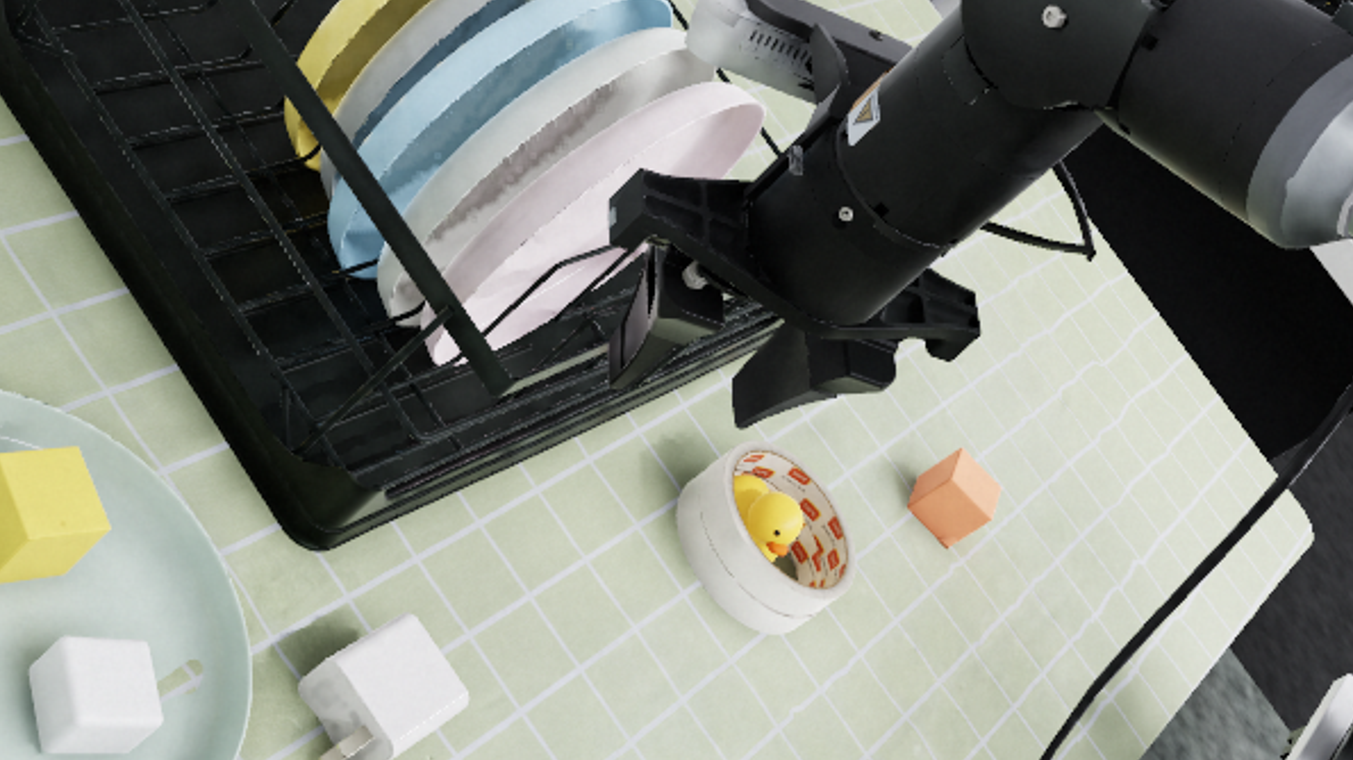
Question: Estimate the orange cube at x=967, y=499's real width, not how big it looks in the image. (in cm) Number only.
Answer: 4.7

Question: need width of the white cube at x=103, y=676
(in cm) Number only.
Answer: 4.3

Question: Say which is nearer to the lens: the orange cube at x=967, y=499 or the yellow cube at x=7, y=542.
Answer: yellow cube

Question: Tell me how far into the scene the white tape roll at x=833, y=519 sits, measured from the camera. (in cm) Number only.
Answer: 101.1

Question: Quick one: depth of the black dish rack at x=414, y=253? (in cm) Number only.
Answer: 74.8

